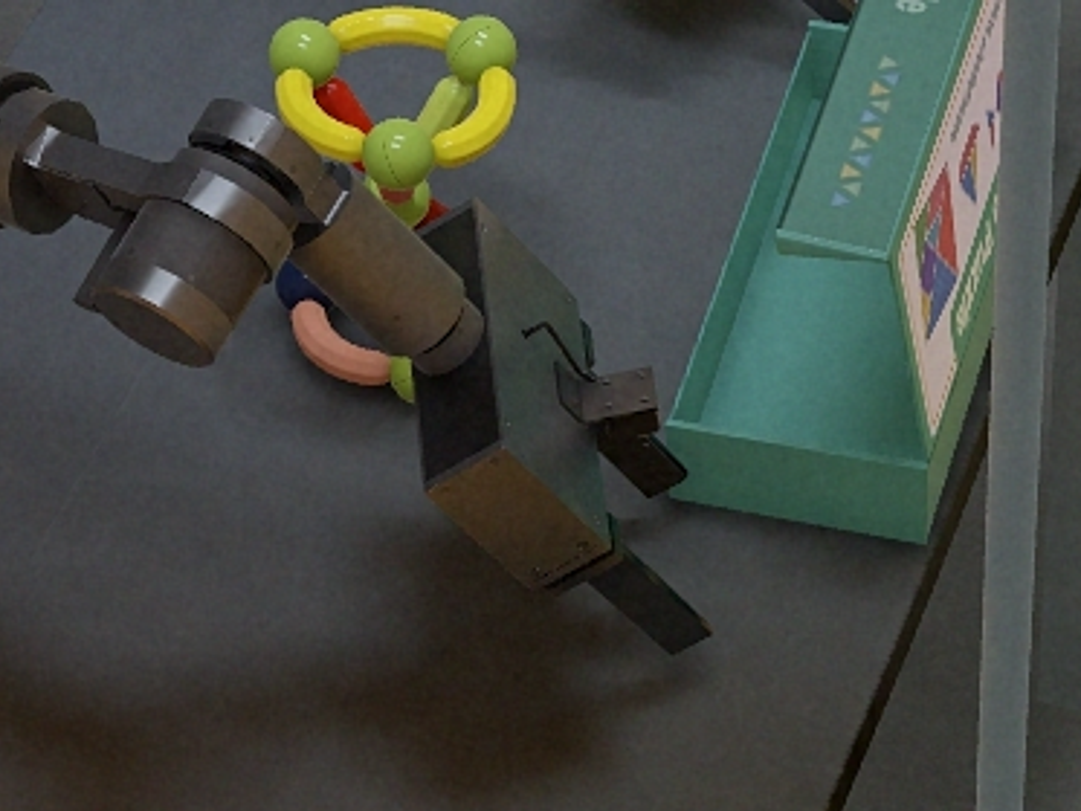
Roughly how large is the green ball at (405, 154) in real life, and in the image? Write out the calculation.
Physical span ≈ 3.4 cm
Endpoints: (362, 154), (434, 154)
Span in pixels = 434 - 362 = 72 px
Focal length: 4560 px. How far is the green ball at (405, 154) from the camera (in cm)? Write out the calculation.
Distance = focal length * physical span / span in pixels = 4560 * 3.4 / 72 = 215.3 cm
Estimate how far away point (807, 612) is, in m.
2.152
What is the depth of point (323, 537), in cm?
219.8
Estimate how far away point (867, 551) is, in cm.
217.9
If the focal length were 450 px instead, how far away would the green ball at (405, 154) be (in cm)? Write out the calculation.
Distance = focal length * physical span / span in pixels = 450 * 3.4 / 72 = 21.2 cm
